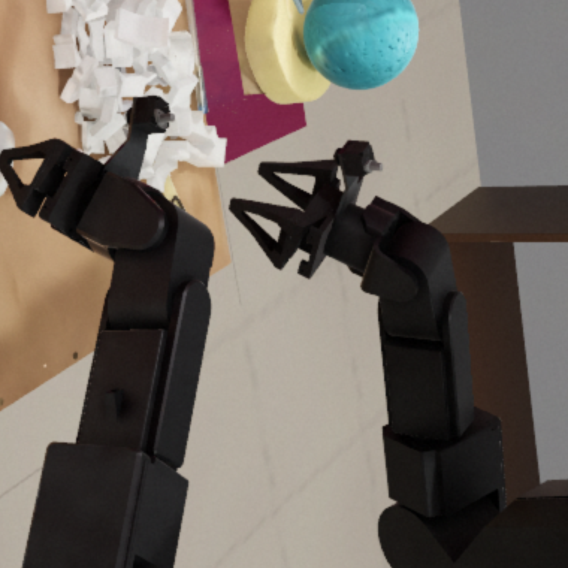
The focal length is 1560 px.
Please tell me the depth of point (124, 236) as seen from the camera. Looking through the camera, point (124, 236) is about 1.25 m away.
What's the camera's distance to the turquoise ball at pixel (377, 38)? In camera coordinates, the turquoise ball at pixel (377, 38) has a depth of 1.13 m.
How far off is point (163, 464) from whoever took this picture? Point (163, 464) has a depth from the camera of 1.18 m.
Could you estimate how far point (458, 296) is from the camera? Judging by eye, point (458, 296) is 1.51 m from the camera.
